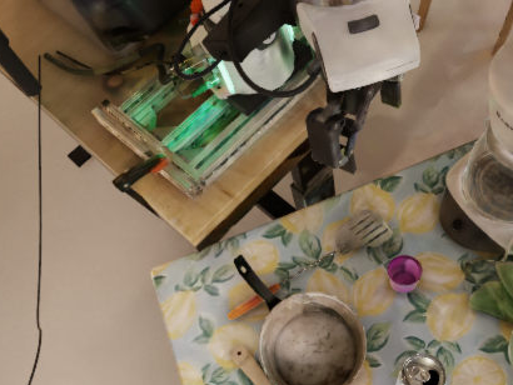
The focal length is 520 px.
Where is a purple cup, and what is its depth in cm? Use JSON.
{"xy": [401, 276], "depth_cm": 84.2}
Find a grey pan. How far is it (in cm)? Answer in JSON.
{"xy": [319, 360], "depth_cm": 80.4}
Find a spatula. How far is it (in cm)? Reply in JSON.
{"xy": [343, 234], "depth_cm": 87.5}
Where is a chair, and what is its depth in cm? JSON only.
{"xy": [503, 34], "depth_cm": 189.3}
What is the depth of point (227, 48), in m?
0.414
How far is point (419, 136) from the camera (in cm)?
183.8
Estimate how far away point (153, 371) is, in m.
1.622
